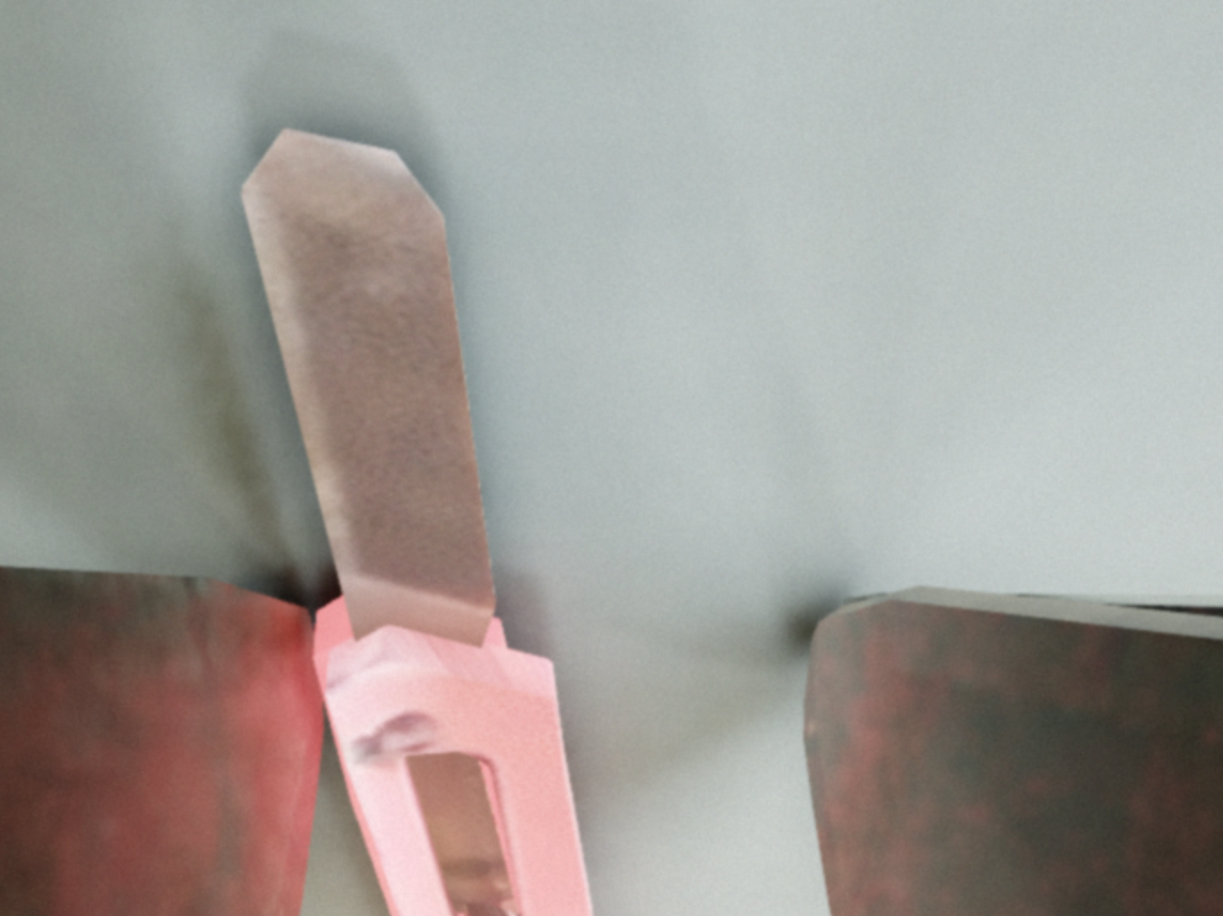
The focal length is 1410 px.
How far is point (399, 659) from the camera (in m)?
0.085
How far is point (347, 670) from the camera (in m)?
0.086
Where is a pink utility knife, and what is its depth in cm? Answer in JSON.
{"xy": [407, 615], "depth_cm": 8.6}
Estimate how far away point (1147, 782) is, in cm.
4.2
